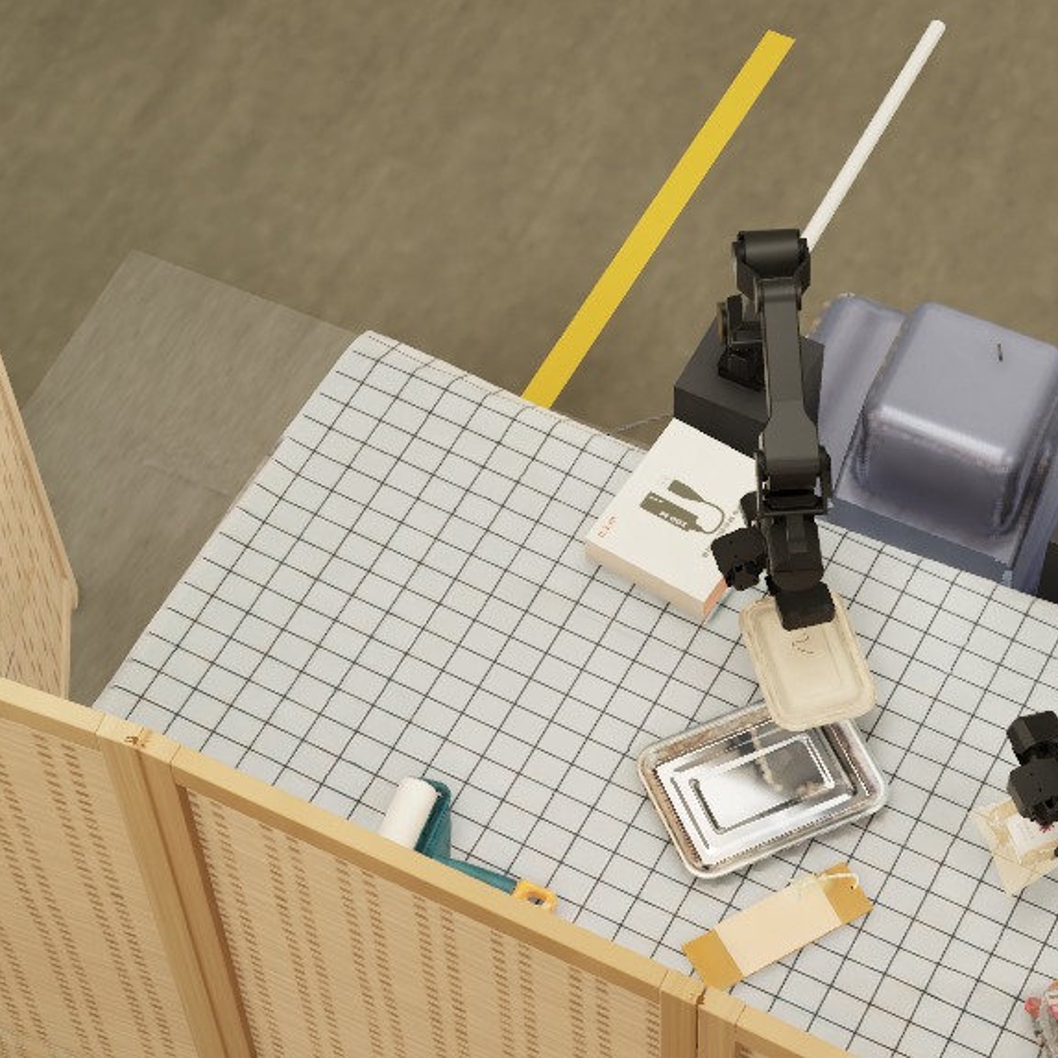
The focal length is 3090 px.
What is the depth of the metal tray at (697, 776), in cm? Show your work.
Real span: about 25.2 cm
Edges: (661, 820), (862, 736)
Span in the image = sqrt((862 - 661)^2 + (820 - 736)^2) = 218 px
Distance = focal length * real span / span in the image = 3090 * 25.2 / 218 = 357.2 cm
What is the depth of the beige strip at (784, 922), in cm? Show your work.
Real span: about 20.9 cm
Edges: (696, 970), (858, 882)
Span in the image = sqrt((858 - 696)^2 + (970 - 882)^2) = 184 px
Distance = focal length * real span / span in the image = 3090 * 20.9 / 184 = 351.0 cm
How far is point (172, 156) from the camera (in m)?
4.88
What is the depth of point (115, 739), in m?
2.41
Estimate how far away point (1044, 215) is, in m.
4.90
